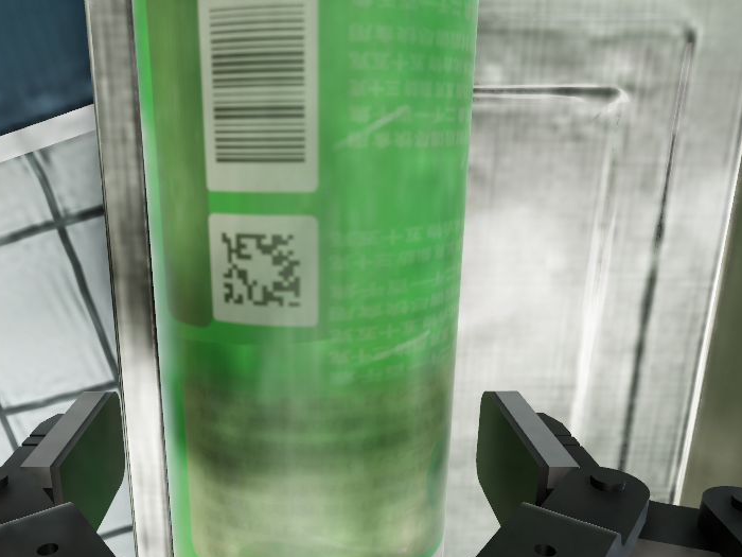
Operator: Measure the sideways offset of point <10, 16> from the jaws. (in meters)
Robot: 0.073 m to the left
Operator: How far ahead along the tool axis is point <10, 16> from the TCP in meters?
Robot: About 0.044 m
Operator: Straight-line distance, gripper fingertips to point <655, 135> in meters?
Robot: About 0.115 m
Operator: Please check if the fingers are aligned to point <642, 33> within 0.05 m.
Robot: Nope
Operator: How far ahead along the tool axis is point <642, 33> from the TCP in meters?
Robot: About 0.037 m
